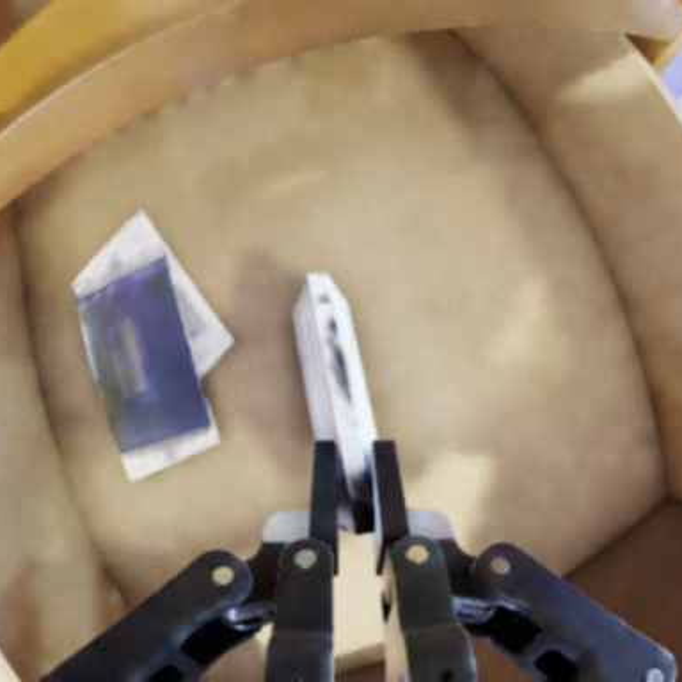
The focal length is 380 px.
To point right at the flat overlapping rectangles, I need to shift 93 millimetres left and 14 millimetres up.
